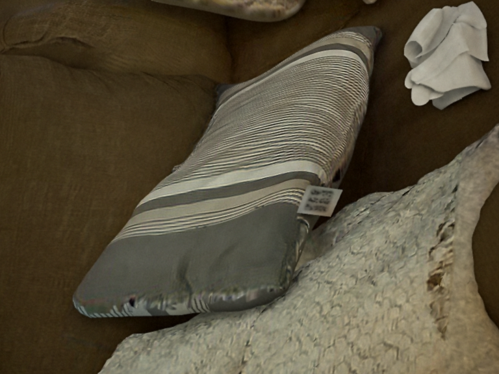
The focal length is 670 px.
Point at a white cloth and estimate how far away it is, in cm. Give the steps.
Location: (443, 65)
Edge pixels: (407, 59), (487, 53)
Apparent size = sqrt((487 - 407)^2 + (59 - 53)^2) = 80 px
Actual size ≈ 11.8 cm
Depth = focal length * actual size / apparent size = 670 * 11.8 / 80 = 98.8 cm
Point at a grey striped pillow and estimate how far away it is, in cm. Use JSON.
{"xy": [238, 258], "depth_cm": 74.5}
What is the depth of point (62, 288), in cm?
90.6
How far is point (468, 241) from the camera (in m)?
0.582
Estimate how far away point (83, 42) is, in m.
1.268
